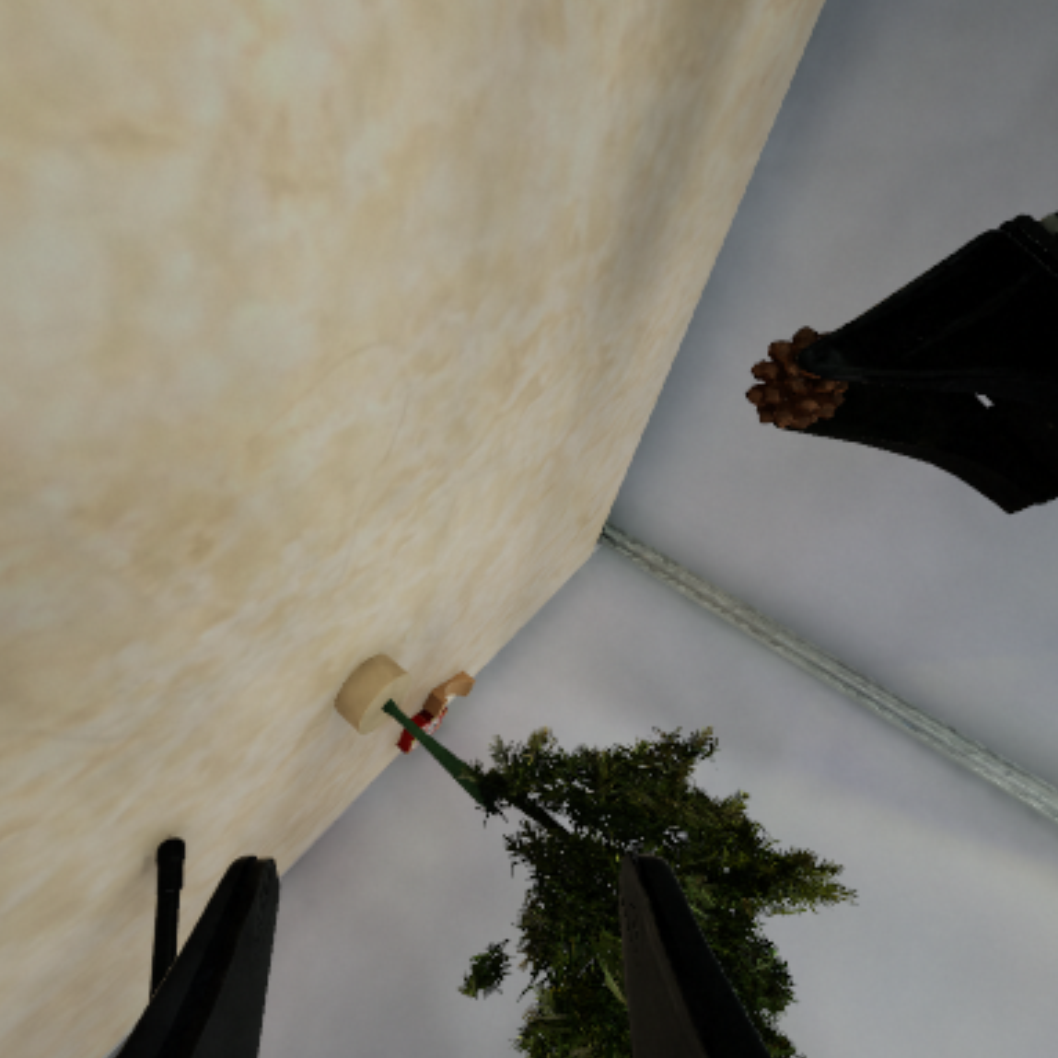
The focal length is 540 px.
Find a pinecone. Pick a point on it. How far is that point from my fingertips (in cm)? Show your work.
Where the fingertips would meet: at (450, 909), depth ≈ 9.5 cm
Pinecone: at (799, 399), depth ≈ 24.6 cm
Ahead = object depth - fingertip depth = 24.6 - 9.5 = 15.1 cm
Right of the fingertips ≈ 15.6 cm
Down from the fingertips ≈ -13.7 cm
Total distance = √(ahead² + right² + down²) = √(15.1² + 15.6² + (-13.7)²) = 25.7 cm
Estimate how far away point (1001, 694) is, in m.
0.687
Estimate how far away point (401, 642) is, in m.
0.478
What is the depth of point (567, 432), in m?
0.506
